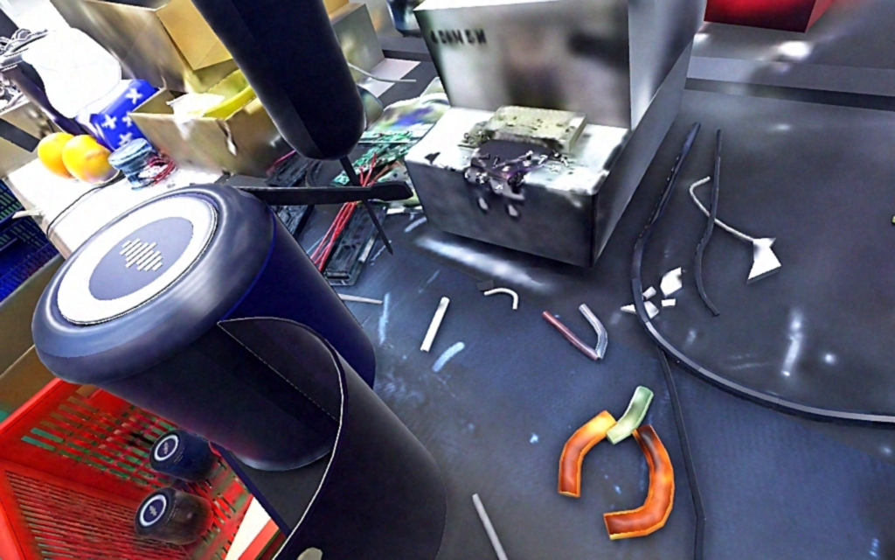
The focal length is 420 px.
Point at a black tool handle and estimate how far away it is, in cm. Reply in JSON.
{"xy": [318, 87], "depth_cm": 14.9}
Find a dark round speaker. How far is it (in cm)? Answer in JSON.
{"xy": [188, 297], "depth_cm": 16.0}
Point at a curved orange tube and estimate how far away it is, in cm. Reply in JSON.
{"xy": [660, 482], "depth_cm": 20.5}
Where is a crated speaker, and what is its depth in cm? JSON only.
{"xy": [174, 448], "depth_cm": 112.1}
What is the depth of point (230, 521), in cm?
111.8
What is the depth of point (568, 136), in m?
0.26
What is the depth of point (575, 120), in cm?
26.3
